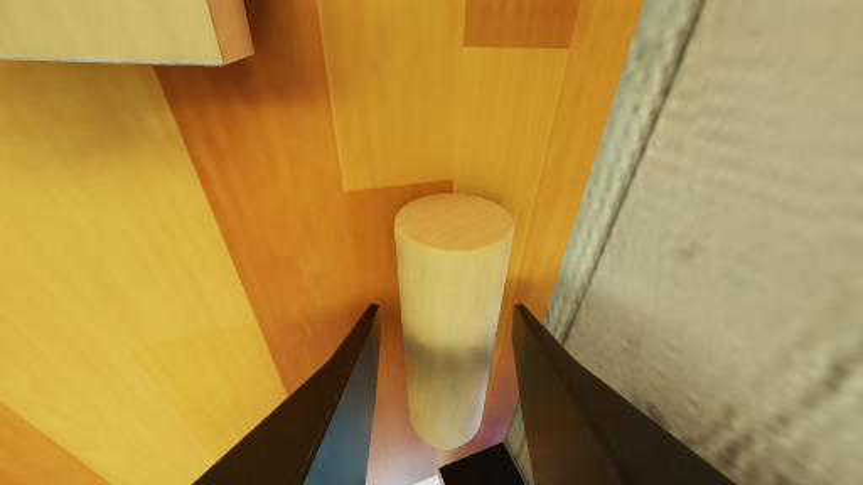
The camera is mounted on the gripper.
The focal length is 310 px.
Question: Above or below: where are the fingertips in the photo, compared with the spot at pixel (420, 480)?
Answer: In the photo, the fingertips are above the spot at pixel (420, 480).

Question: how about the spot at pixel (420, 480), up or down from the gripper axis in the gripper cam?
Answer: Head down to aim at the spot at pixel (420, 480).

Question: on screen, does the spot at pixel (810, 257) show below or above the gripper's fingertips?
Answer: In the picture, the spot at pixel (810, 257) is above the gripper's fingertips.

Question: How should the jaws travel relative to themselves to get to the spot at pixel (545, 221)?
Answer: You'd move 35 millimeters right, 28 millimeters up and 18 millimeters forward.

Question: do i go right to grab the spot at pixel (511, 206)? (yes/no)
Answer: Yes

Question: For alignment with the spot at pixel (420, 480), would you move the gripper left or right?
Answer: I'm going with left.

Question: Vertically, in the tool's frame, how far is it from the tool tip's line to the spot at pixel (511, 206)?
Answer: 35 millimeters up.

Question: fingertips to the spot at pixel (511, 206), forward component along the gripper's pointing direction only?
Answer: The spot at pixel (511, 206): 11 millimeters.

